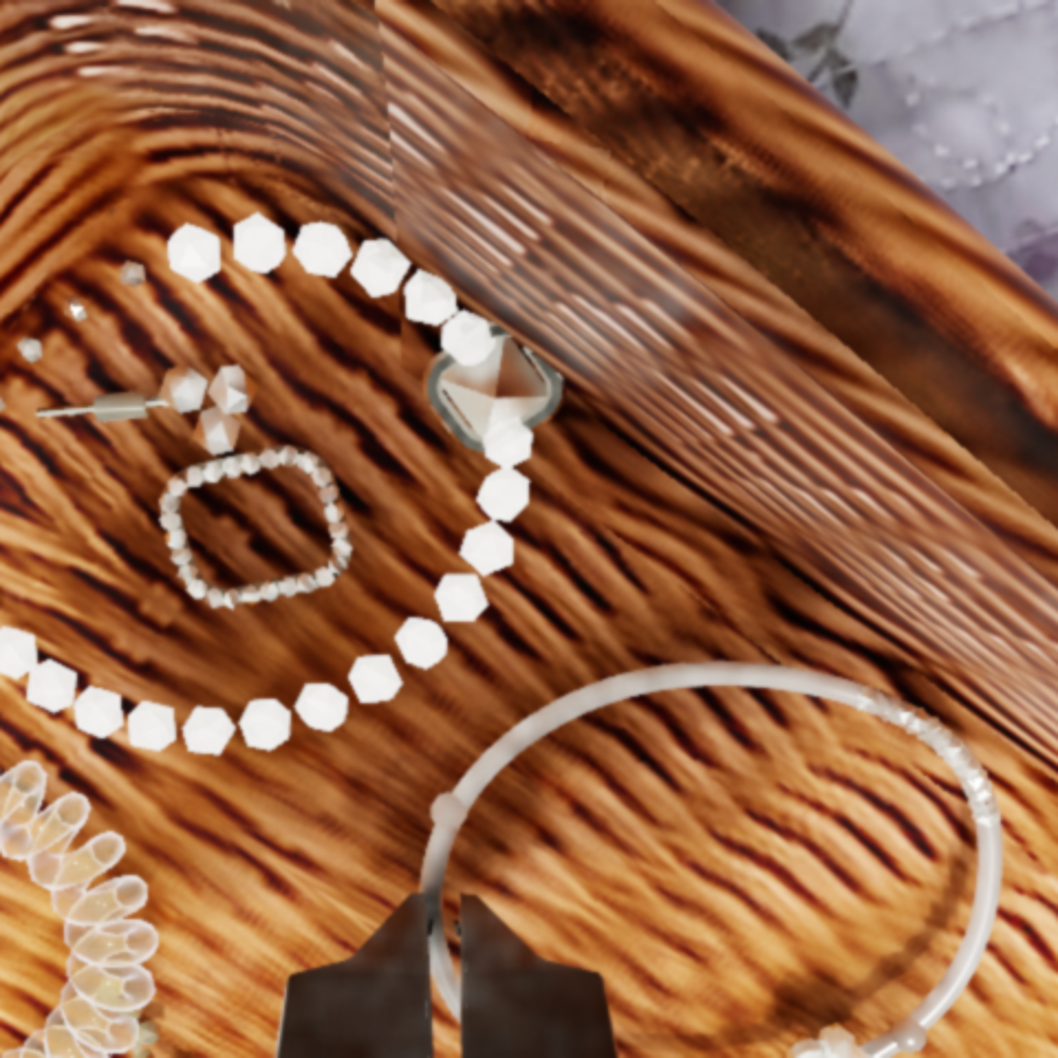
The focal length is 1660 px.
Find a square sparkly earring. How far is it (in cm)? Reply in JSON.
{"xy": [252, 466], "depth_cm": 16.7}
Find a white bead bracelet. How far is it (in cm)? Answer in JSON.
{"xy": [463, 373], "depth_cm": 16.4}
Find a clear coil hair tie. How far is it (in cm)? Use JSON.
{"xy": [117, 973], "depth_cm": 19.2}
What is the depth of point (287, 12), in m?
0.120
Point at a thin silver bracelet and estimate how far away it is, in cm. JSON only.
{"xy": [924, 1012], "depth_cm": 18.4}
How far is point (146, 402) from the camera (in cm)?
16.6
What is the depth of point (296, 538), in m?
0.176
